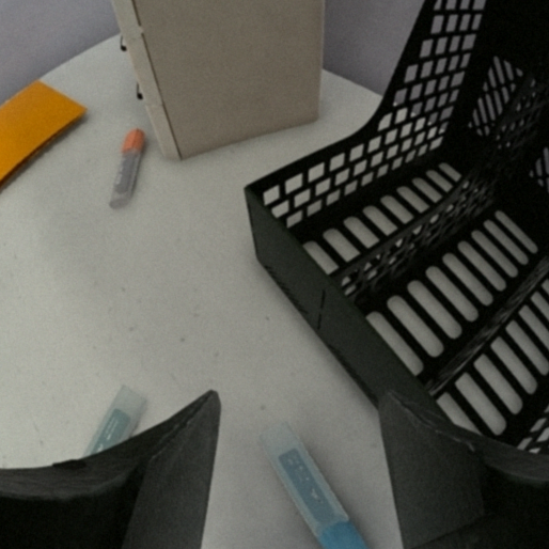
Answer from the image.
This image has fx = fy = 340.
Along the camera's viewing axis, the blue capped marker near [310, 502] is 7.2in out.
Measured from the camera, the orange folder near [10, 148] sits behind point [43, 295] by 4.6in.
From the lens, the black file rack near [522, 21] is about 7.0in away.
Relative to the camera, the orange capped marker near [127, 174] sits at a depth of 13.4in.
